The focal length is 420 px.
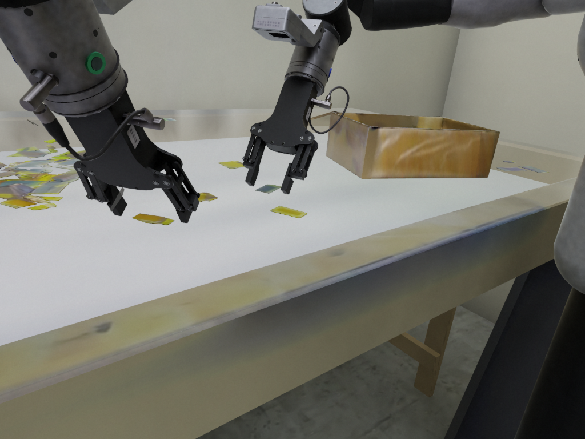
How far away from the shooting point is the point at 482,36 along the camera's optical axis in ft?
5.812

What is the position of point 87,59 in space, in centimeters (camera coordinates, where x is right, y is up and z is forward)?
(-12.4, 9.7, 25.2)

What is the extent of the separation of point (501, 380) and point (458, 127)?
2.136 ft

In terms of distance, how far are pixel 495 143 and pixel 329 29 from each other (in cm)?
33.9

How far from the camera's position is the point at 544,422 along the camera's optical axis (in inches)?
16.25

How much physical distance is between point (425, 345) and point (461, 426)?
0.370 m

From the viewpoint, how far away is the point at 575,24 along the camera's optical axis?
151.2 centimetres

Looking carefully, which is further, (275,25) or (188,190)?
(275,25)

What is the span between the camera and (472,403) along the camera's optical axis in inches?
41.87

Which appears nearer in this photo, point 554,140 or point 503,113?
point 554,140

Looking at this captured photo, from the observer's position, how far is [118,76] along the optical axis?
11.09 inches

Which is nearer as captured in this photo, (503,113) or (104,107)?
(104,107)

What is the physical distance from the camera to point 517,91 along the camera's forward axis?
1701 millimetres

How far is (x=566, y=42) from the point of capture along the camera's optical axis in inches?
60.72

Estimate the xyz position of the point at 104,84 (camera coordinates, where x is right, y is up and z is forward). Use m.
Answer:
(-0.122, 0.087, 0.271)

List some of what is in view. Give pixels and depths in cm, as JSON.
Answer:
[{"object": "brown cardboard box", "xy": [419, 147], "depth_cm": 64.8}, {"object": "yellow slab", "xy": [164, 221], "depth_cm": 41.5}]

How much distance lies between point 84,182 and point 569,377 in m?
0.477

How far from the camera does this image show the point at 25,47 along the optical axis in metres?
0.235
